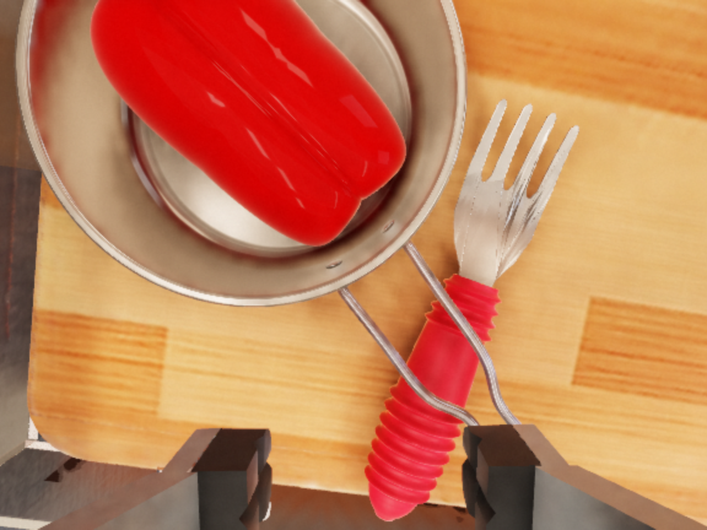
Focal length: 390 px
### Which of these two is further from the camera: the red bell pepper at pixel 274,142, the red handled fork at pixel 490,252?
red handled fork

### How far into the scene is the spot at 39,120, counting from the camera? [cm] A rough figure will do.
9

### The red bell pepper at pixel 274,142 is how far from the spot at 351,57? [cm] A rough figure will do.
6

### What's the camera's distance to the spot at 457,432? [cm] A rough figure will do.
12

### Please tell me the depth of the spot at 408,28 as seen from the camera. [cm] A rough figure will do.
11

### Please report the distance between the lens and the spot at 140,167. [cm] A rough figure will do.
12

